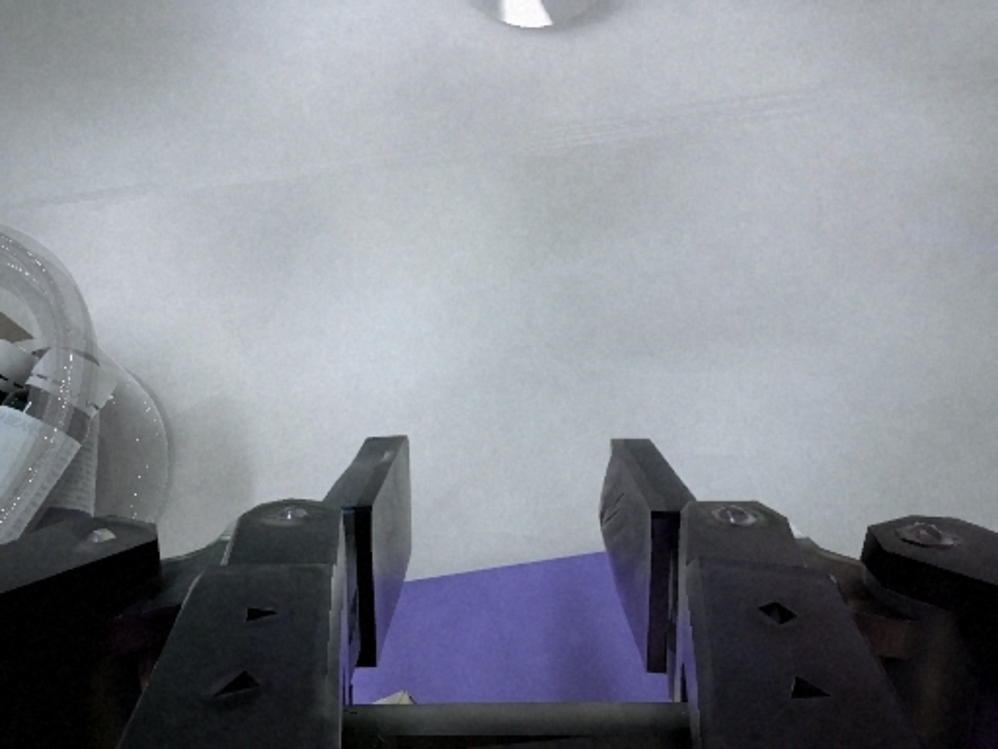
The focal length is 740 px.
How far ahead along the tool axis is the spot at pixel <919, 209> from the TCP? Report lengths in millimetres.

149 millimeters

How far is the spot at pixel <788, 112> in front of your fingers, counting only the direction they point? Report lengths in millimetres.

180 millimeters

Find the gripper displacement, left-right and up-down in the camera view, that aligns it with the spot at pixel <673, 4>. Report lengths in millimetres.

75 millimeters right / 140 millimeters up

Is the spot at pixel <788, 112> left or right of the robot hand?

right

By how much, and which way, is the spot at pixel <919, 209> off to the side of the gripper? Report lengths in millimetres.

150 millimeters right

